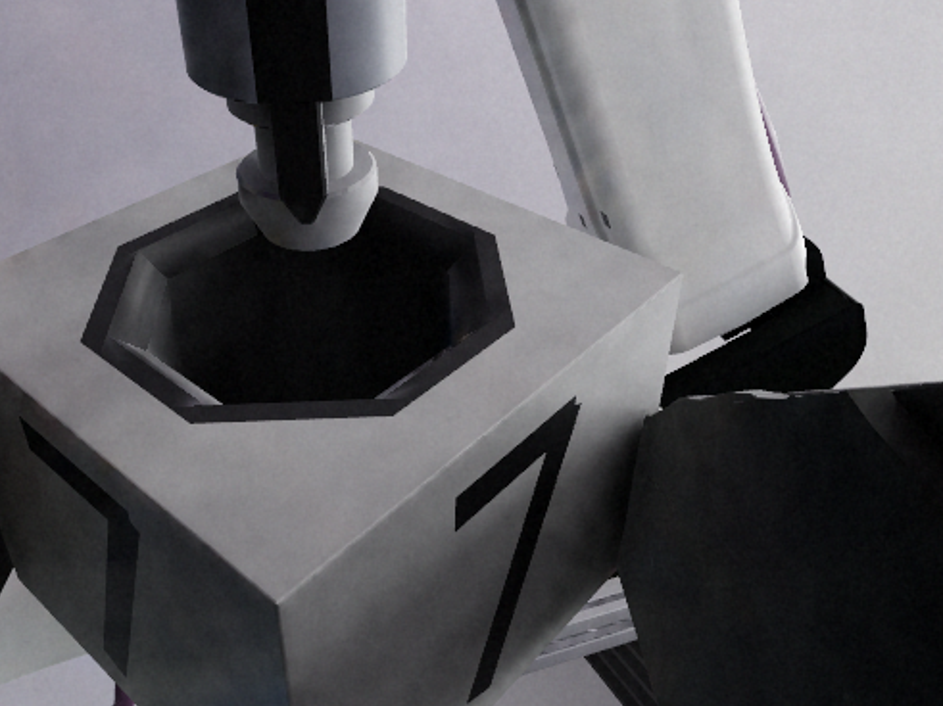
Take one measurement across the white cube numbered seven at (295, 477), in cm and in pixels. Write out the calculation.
True span: about 6.4 cm
Edges: (30, 591), (675, 315)
Apparent span = sqrt((675 - 30)^2 + (591 - 315)^2) = 702 px
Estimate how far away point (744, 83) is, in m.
0.252
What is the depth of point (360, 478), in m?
0.062
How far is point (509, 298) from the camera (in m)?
0.079
